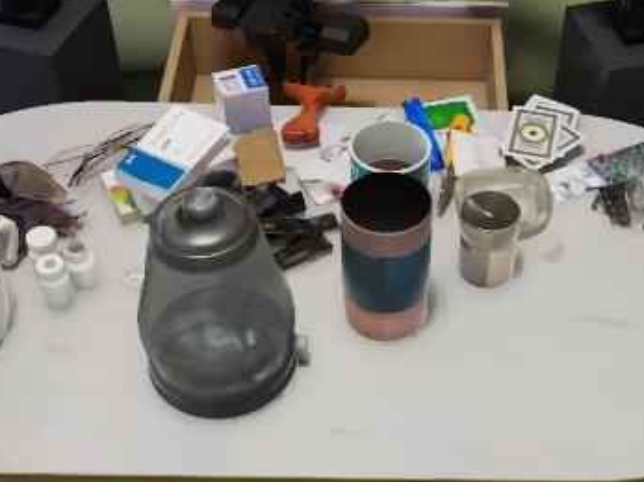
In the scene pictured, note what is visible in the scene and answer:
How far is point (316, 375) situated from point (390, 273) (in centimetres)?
12.4

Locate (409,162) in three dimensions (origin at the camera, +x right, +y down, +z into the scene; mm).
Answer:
(91, -81, 1176)

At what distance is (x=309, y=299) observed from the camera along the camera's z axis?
43.58 inches

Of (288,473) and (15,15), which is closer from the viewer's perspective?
(288,473)

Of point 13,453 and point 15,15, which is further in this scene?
point 15,15

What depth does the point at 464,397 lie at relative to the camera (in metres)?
1.017

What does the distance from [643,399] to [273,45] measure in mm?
589

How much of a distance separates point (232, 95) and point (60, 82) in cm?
29.1

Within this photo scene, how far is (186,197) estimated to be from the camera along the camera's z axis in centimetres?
91.1

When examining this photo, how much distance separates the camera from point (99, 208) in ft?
3.952

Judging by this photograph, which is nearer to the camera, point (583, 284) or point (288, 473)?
point (288, 473)

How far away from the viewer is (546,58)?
5.218ft

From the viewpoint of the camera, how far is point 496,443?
0.981 meters

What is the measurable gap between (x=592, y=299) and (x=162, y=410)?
421 millimetres

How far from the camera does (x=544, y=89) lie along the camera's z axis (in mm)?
1612

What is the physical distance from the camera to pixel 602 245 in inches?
45.04

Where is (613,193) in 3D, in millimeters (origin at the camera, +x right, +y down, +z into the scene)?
(310, -51, 1189)
